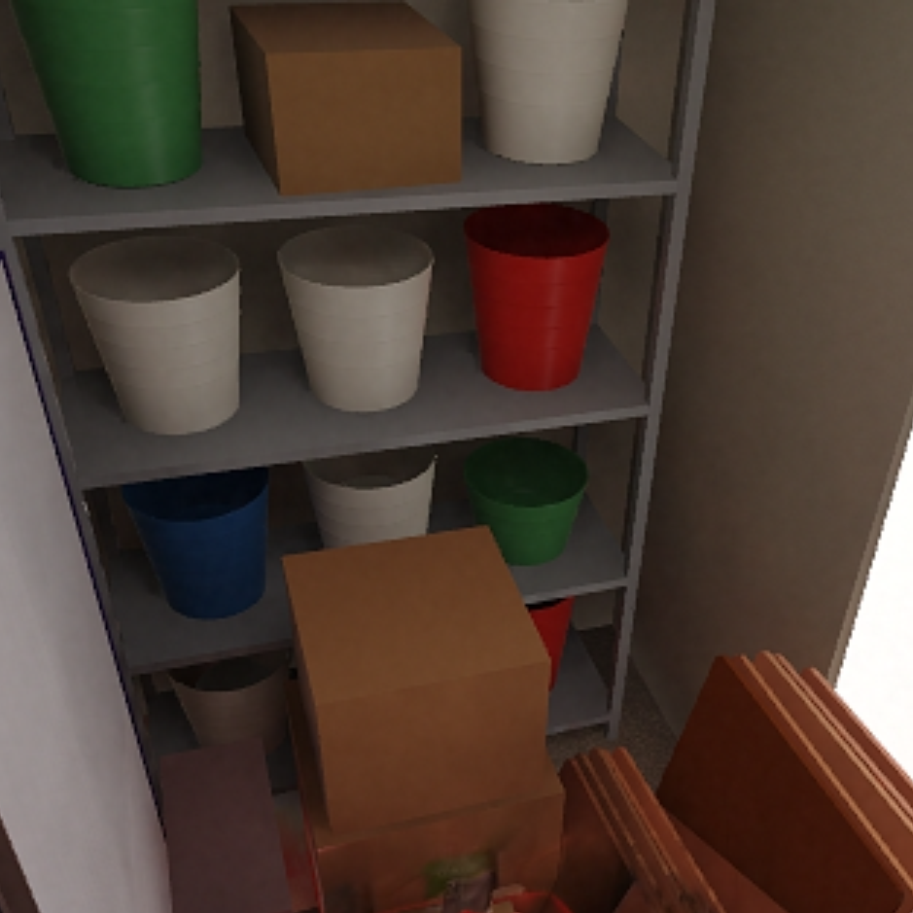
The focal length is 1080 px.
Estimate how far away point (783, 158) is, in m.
2.009
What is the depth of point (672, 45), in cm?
230.8
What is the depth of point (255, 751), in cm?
214.3
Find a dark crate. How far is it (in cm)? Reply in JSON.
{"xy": [199, 815], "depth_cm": 201.5}
